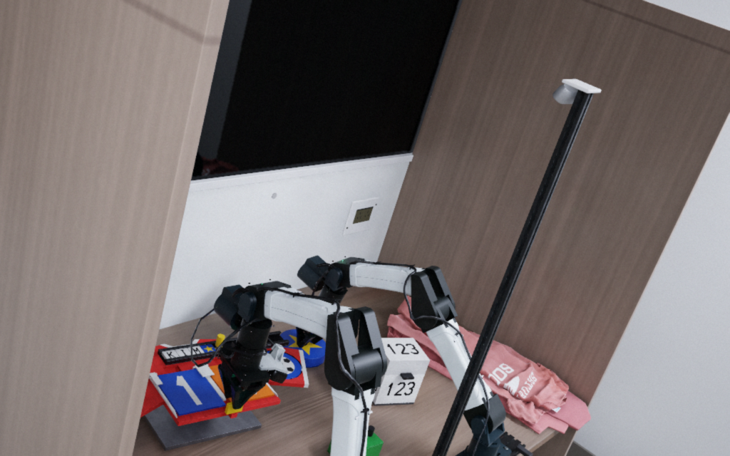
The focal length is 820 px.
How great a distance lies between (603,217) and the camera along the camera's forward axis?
7.164ft

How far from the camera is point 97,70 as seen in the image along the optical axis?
29.58 inches

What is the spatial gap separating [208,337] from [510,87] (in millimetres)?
1067

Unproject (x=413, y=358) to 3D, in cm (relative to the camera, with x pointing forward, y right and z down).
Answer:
(199.4, 11.8, 31.7)

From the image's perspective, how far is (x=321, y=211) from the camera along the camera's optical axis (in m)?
2.332

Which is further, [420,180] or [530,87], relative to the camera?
[420,180]

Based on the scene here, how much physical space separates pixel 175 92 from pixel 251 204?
1.409 m

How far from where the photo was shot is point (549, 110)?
2237 millimetres

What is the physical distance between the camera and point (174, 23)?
0.674 metres

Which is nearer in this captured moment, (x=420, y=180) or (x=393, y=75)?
(x=393, y=75)

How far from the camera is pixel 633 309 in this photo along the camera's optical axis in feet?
7.113

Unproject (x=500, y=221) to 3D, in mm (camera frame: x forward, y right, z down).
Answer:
(2384, 391, -20)

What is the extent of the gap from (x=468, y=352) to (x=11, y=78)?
122.7cm

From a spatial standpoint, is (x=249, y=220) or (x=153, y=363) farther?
(x=249, y=220)

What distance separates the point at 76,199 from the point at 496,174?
5.588 feet

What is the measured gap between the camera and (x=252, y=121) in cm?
195.8

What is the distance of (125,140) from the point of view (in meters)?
0.740
